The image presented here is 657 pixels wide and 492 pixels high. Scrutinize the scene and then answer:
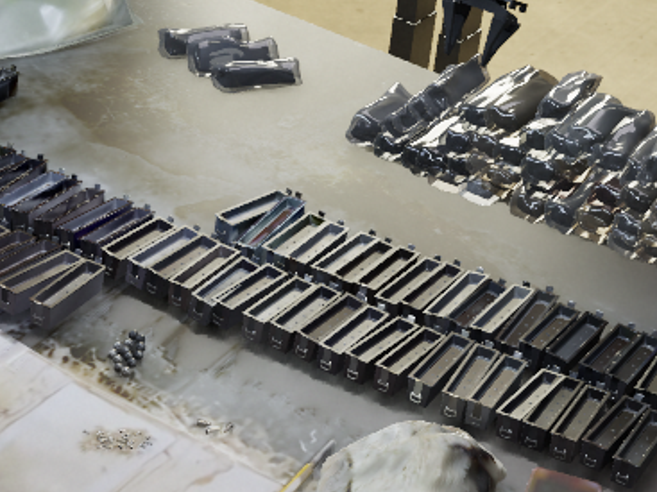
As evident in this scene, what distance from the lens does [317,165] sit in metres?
2.67

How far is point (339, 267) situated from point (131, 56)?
67.7 cm

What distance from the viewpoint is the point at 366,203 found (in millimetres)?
2597

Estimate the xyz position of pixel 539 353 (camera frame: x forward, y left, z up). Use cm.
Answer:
(227.1, -25.6, -13.0)

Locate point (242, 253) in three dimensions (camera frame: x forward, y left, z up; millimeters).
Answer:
(2420, 111, -9)

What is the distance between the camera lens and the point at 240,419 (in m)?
2.17

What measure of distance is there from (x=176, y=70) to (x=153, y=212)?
1.521 ft

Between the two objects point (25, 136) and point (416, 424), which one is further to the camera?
point (25, 136)

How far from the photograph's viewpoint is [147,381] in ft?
7.26

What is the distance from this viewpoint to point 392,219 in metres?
2.57

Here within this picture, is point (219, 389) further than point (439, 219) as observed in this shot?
No

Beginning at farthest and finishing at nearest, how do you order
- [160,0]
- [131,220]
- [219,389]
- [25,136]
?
1. [160,0]
2. [25,136]
3. [131,220]
4. [219,389]

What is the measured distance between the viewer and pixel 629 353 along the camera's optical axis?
229.9 cm

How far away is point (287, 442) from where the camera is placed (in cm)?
214.5

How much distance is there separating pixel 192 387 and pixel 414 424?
0.31 metres

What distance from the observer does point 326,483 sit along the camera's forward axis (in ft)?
6.54

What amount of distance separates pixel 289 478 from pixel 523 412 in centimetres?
29.5
